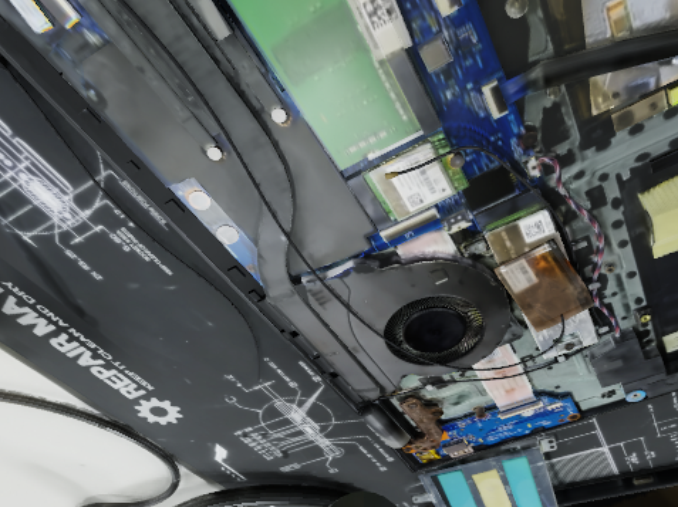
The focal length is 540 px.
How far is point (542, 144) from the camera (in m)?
0.171
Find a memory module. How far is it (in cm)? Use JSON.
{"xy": [323, 46], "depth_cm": 14.4}
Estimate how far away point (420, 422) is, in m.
0.268
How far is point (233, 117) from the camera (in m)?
0.157
